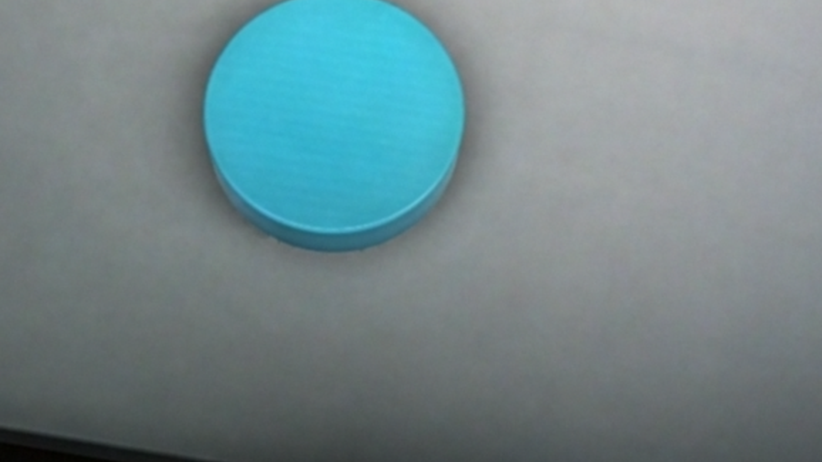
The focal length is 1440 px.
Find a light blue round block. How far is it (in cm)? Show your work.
Pixel: (377, 142)
Edges: (203, 122), (465, 122)
Apparent size = 465 − 203 = 262 px
True size ≈ 5.1 cm
Distance from the camera = focal length × true size / apparent size = 1440 × 5.1 / 262 = 28.0 cm
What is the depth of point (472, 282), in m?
0.288
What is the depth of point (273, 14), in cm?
29.0
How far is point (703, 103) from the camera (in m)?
0.303
